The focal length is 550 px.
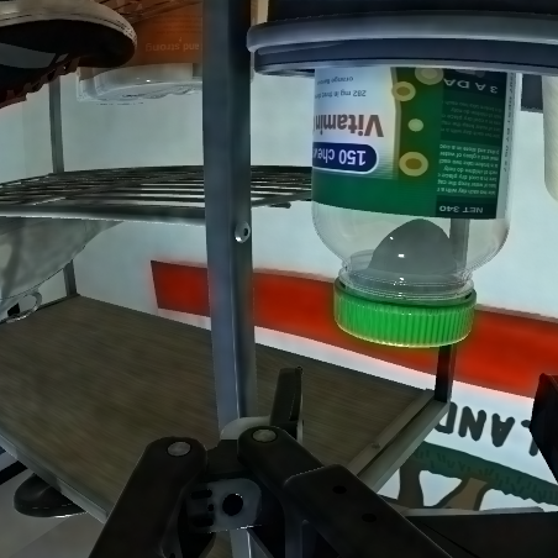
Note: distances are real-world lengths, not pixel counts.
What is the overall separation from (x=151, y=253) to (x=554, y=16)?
1.251 metres

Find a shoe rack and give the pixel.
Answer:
[40,399]

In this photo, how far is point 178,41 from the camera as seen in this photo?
0.655 metres

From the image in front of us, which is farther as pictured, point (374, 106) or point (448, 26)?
point (374, 106)

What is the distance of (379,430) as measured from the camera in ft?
1.416

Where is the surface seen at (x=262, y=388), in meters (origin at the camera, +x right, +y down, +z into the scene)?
(-0.016, 0.104, 0.511)

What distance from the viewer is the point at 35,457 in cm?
39.5

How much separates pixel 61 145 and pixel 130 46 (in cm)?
29.6

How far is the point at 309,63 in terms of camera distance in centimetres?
17.5

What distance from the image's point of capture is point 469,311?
20.5cm

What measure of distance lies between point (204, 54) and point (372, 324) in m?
0.120

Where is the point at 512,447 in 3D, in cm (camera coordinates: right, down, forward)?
(41.9, 29.1, 87.5)

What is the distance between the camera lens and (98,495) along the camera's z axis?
1.144 ft

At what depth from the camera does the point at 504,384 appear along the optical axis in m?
0.863

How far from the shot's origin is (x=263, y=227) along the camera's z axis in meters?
1.103

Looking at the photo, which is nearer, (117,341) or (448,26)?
(448,26)

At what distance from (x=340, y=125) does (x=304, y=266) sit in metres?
0.885
